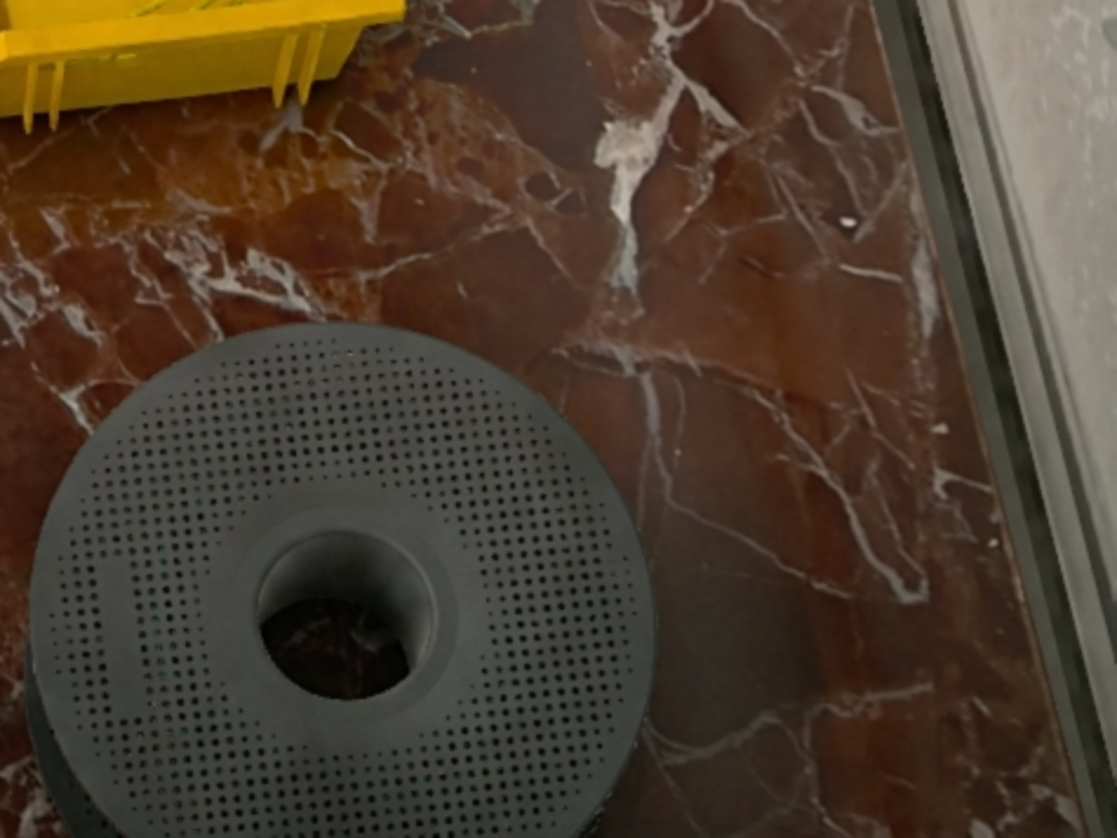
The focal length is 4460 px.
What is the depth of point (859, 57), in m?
1.58
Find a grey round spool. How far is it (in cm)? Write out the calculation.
Location: (466, 530)
Opposite edges: (31, 580), (651, 580)
Apparent size = 651 − 31 = 620 px
Physical size ≈ 19.7 cm
Depth = focal length × physical size / apparent size = 4460 × 19.7 / 620 = 141.7 cm
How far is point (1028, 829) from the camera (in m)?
1.46
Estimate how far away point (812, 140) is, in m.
1.57
